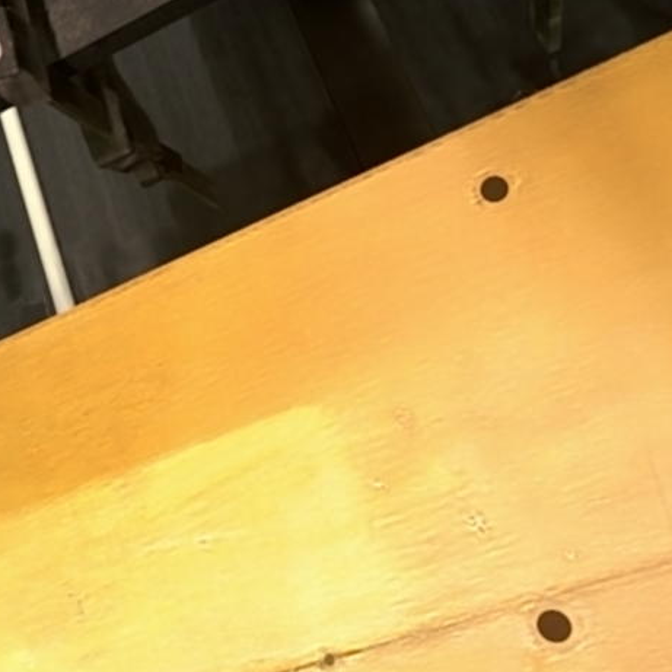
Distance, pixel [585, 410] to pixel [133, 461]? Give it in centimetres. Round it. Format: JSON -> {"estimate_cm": 15}
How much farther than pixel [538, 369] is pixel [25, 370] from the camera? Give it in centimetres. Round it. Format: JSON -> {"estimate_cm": 4}
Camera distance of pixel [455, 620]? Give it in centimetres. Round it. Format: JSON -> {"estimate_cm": 27}
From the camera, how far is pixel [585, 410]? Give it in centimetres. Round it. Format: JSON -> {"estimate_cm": 26}
